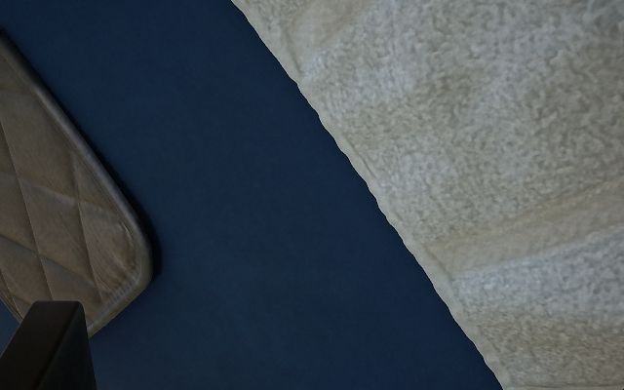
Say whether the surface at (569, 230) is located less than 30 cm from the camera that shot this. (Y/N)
Y
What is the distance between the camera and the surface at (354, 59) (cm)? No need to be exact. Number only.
23
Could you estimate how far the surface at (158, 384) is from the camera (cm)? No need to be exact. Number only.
45
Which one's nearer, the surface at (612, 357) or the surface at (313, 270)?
surface at (612, 357)
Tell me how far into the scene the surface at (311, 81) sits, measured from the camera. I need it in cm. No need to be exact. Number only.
25
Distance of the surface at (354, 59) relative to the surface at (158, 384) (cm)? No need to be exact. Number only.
29
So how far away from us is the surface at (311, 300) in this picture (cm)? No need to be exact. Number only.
31
